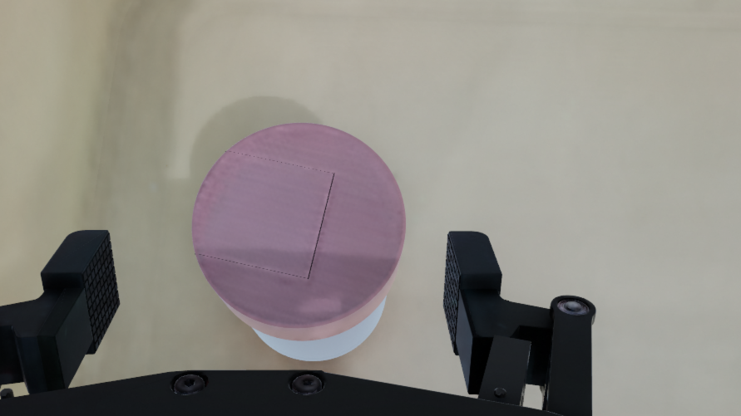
How wide is the pink cap, so I know how far to open the claw? Answer in cm. Roughly is fine.
Answer: Around 5 cm across.
Could you estimate how far the pink cap is from the camera? Answer in cm. Roughly is fine.
Answer: 17 cm.
